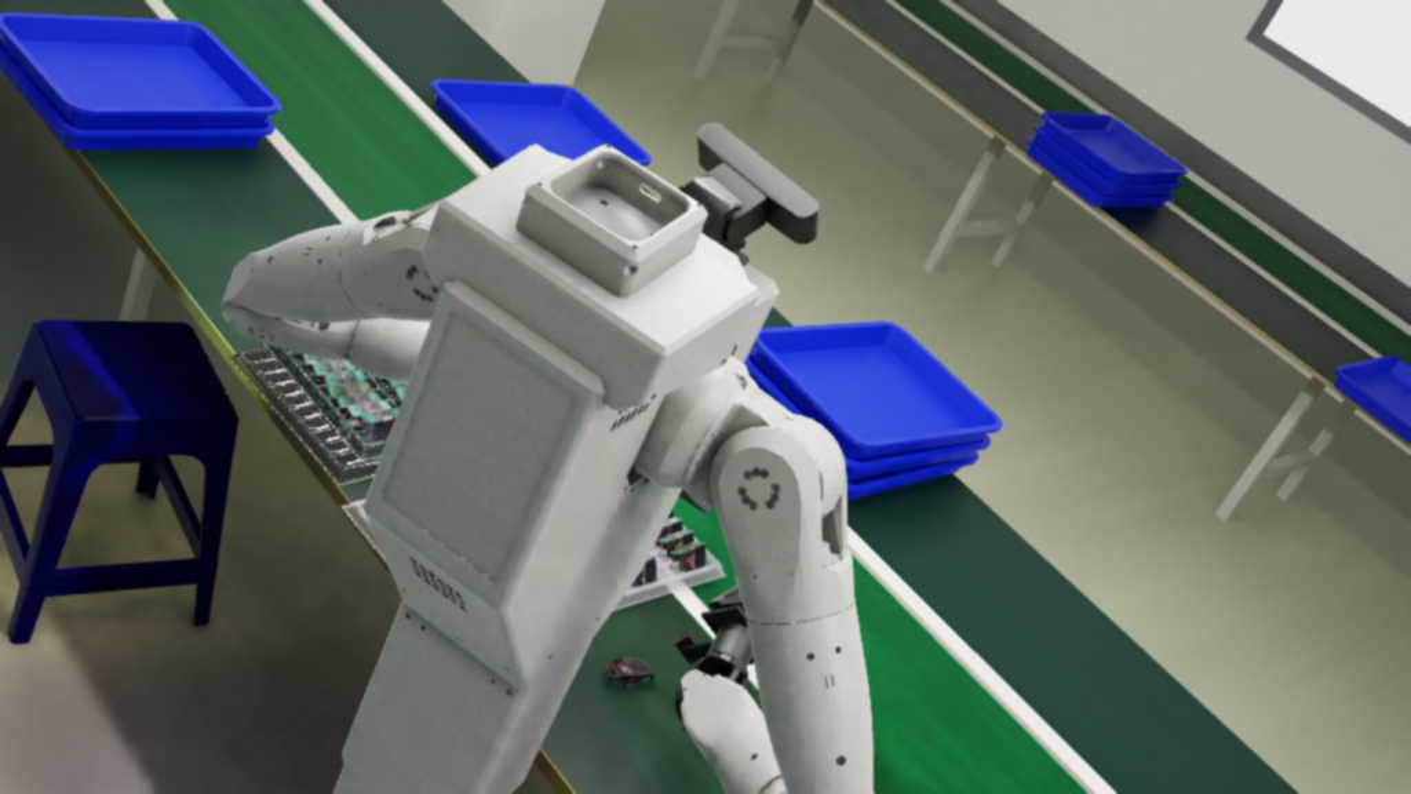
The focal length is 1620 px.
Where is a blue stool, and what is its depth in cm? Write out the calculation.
Location: (102, 397)
Opposite edges: (119, 321), (119, 591)
Size in the image = 591 − 321 = 270 px
Actual size ≈ 49.0 cm
Depth = focal length × actual size ÷ size in the image = 1620 × 49.0 ÷ 270 = 294.0 cm
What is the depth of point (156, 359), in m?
2.919
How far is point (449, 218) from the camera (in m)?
1.463
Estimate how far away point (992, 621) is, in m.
2.832
